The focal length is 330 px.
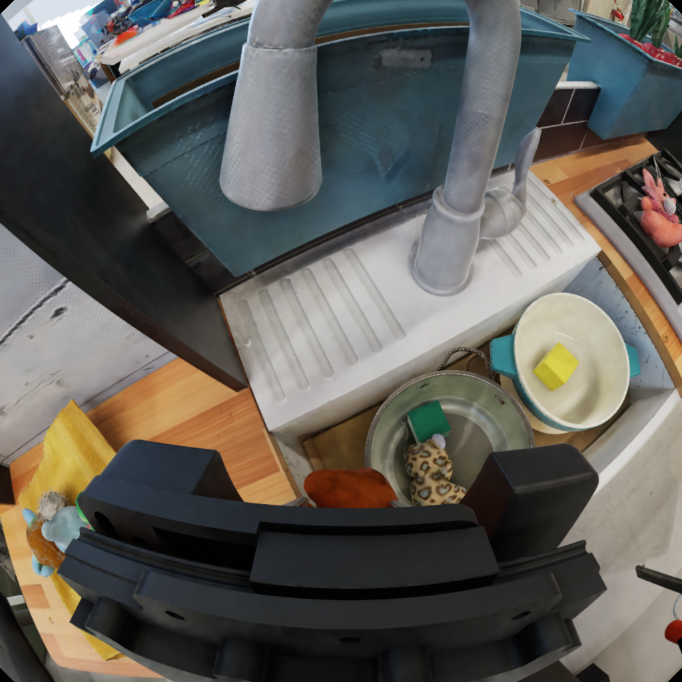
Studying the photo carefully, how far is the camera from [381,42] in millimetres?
87

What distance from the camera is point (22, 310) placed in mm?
116

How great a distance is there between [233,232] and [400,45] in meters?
0.118

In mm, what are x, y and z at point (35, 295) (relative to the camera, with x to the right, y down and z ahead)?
(-160, -24, 116)

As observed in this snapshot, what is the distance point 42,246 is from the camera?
0.217 feet

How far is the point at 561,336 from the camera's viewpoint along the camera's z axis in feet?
0.951

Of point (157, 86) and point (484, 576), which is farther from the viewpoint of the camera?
point (157, 86)

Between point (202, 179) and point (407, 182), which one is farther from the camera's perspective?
point (407, 182)

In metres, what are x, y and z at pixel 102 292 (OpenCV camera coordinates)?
(-0.086, -0.017, 0.094)

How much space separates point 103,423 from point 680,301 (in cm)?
52.4

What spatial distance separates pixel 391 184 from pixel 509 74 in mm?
101

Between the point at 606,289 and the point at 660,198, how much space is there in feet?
0.373

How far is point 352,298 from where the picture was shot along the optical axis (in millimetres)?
234

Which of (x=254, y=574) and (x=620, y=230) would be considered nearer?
(x=254, y=574)

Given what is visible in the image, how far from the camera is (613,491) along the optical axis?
1.968ft

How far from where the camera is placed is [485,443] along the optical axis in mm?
269

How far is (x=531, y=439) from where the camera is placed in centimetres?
20.7

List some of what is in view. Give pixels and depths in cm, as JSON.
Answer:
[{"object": "orange-pink plush toy", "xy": [655, 202], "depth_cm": 18.2}, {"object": "gray faucet lever", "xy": [506, 212], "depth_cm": 17.6}, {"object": "gray faucet spout", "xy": [262, 136], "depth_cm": 8.0}]
